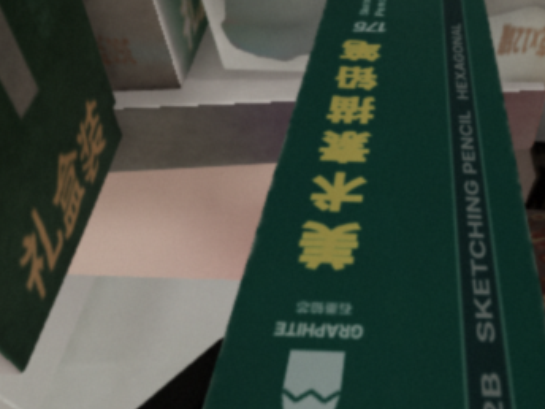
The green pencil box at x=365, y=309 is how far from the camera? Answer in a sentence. It's roughly 8.8 cm from the lens.
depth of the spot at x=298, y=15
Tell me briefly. 20.9 cm.
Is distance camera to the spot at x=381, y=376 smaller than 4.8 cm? no
